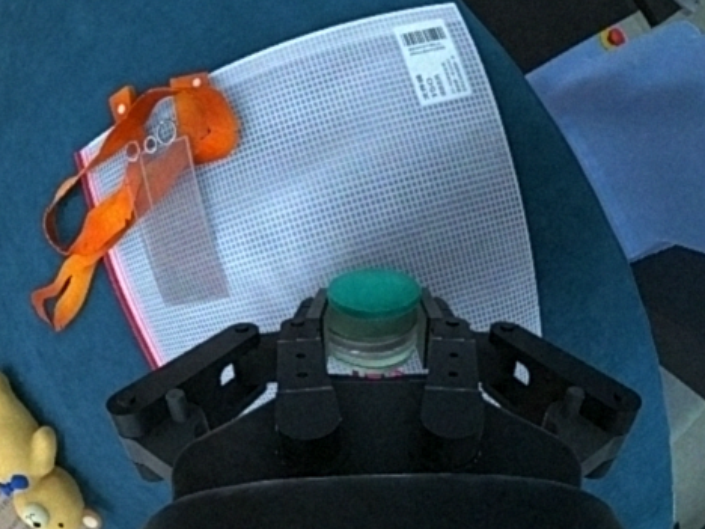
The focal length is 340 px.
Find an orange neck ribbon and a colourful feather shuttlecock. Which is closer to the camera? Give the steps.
Orange neck ribbon: pixel (98, 238), depth ≈ 16.6 cm
Colourful feather shuttlecock: pixel (381, 300), depth ≈ 12.3 cm
Compare the depths: 12.3 < 16.6
Closer: colourful feather shuttlecock
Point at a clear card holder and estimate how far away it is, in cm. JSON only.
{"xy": [180, 207], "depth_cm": 16.0}
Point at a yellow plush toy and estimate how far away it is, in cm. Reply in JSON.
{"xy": [59, 490], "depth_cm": 19.6}
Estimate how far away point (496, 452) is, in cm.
5.4
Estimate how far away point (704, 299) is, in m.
0.279
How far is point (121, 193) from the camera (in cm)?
16.0
